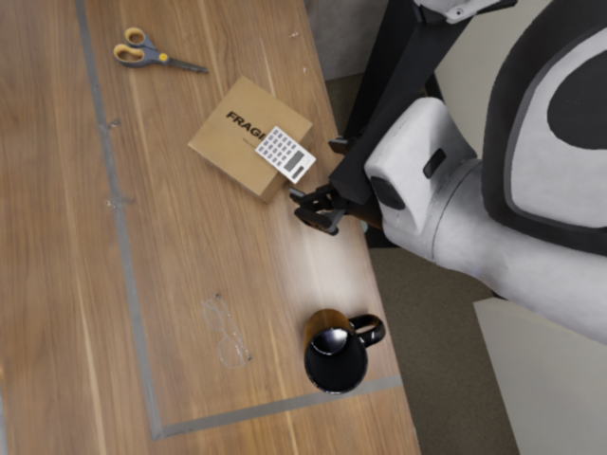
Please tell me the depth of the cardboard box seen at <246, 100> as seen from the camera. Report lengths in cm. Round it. Looking through the camera, the cardboard box seen at <246, 100> is about 38 cm away.
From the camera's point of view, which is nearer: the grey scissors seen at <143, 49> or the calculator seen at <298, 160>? Of the grey scissors seen at <143, 49> and the calculator seen at <298, 160>, the shallower in depth is the calculator.
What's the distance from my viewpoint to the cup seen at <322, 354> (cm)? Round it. The camera sees the cup seen at <322, 354> at a depth of 42 cm.
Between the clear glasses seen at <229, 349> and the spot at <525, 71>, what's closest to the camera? Of the clear glasses seen at <229, 349> and the spot at <525, 71>, the camera is closer to the spot at <525, 71>.
